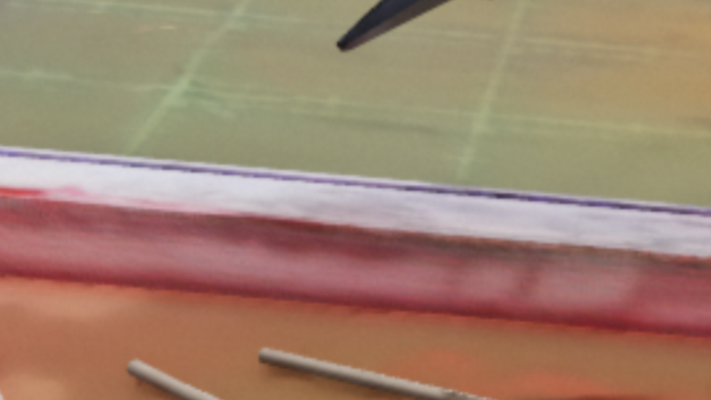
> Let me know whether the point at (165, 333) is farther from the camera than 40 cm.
Yep.
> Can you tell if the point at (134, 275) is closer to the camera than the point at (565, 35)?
Yep.
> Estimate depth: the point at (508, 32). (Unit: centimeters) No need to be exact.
97 cm.
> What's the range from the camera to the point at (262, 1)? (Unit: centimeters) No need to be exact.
100 cm.
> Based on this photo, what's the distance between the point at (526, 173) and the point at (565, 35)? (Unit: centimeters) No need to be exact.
18 cm.
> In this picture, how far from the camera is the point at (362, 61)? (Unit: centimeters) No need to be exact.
92 cm.
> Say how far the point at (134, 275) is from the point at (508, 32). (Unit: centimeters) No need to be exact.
31 cm.
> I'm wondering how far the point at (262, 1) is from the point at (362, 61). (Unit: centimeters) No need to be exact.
9 cm.
